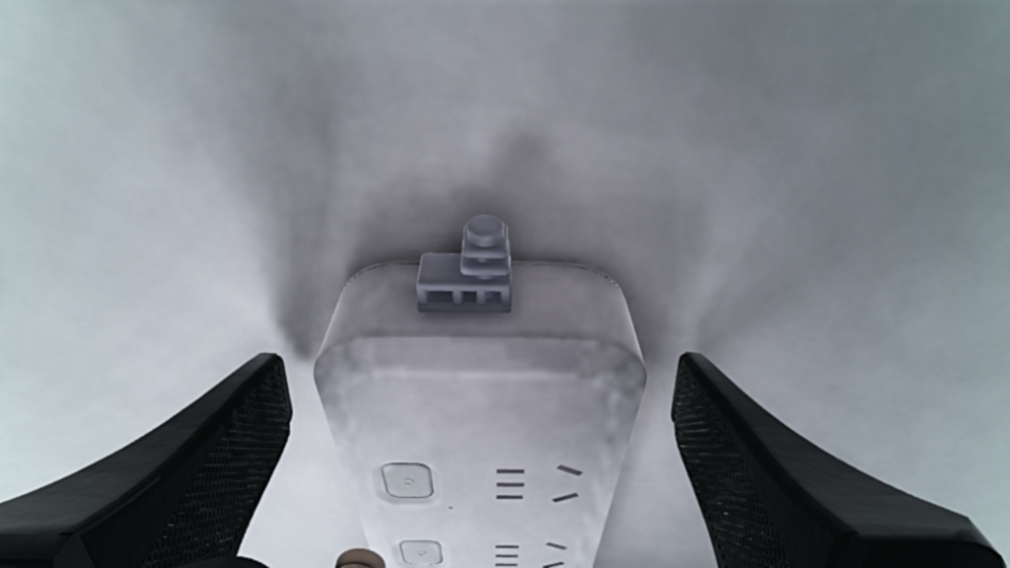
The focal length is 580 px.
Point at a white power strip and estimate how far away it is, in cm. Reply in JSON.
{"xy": [430, 393], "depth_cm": 11.9}
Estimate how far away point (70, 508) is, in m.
0.08
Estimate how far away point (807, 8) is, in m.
0.10
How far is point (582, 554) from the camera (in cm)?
17.3
